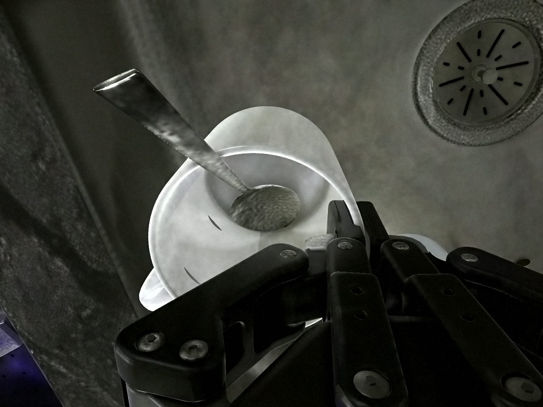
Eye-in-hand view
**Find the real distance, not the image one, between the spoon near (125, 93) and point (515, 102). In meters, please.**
0.342 meters

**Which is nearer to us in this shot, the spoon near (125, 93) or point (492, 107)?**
the spoon near (125, 93)

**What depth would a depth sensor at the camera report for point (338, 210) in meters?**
0.153 meters

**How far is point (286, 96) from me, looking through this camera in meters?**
0.328 meters

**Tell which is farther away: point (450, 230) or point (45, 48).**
point (450, 230)

